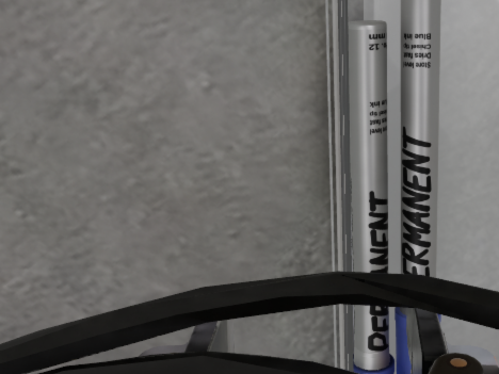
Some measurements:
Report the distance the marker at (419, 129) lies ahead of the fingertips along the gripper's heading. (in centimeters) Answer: 3.1 centimeters.
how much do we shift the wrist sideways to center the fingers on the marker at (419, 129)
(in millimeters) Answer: Right: 32 millimeters.
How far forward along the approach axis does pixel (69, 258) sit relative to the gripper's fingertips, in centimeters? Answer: 4.7 centimeters.
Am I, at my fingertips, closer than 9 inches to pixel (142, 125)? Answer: Yes.
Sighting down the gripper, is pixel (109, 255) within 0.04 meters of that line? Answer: No.
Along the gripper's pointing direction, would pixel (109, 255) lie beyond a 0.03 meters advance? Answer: Yes.
